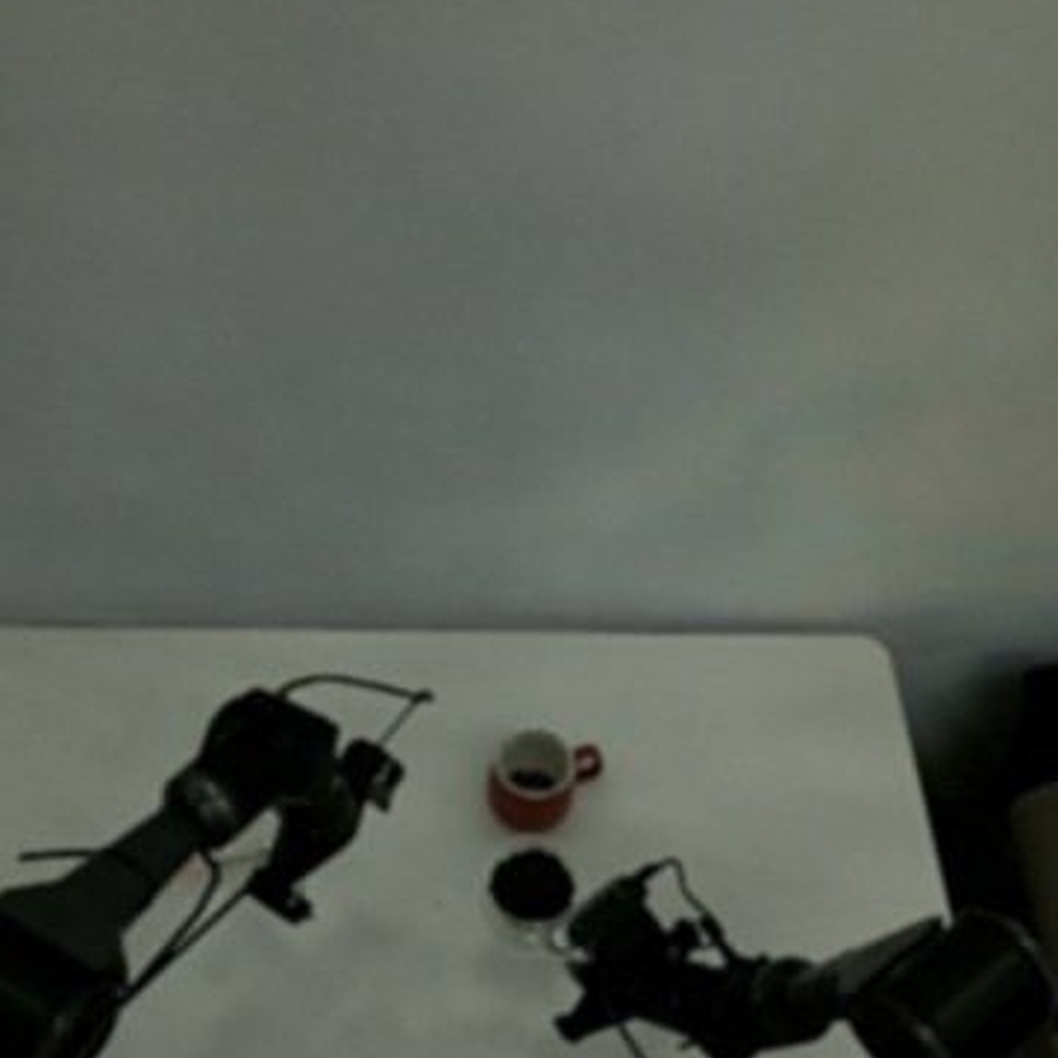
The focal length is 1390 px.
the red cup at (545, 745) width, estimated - 10 cm
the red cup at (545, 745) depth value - 145 cm
